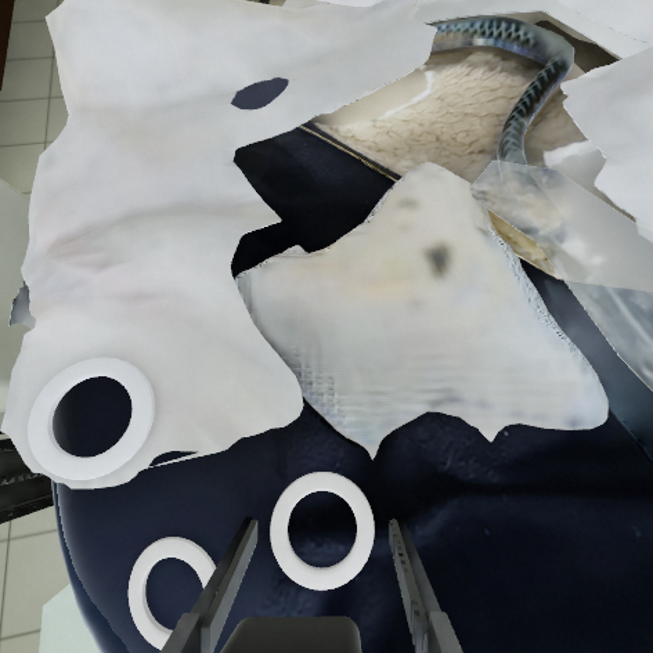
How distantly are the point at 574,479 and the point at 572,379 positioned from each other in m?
0.062

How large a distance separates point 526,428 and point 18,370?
281 millimetres

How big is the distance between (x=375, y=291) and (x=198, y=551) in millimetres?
169

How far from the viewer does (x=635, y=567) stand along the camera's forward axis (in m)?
0.138

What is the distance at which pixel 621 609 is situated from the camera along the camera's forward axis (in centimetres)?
13.3

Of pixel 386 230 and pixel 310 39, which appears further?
pixel 310 39

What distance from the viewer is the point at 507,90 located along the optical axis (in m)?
0.215

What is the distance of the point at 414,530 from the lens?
0.506 feet

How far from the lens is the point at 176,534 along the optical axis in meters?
0.165

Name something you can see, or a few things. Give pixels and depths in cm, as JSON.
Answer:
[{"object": "blue-grey patterned strip", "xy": [554, 74], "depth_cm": 18.9}, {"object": "white ring", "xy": [118, 457], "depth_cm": 13.8}, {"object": "white cloth", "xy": [150, 54], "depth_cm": 22.5}]

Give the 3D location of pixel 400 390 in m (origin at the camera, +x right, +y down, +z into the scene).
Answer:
(0.042, 0.035, 0.152)

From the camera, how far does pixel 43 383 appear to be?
0.499 feet

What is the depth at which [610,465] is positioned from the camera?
0.504 ft

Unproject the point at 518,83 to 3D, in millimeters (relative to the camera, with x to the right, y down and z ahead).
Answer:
(146, -180, 214)

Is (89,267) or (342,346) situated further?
(89,267)

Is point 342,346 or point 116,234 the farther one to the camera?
point 116,234

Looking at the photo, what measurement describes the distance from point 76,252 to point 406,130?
0.772 feet

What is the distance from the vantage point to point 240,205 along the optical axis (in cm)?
18.4
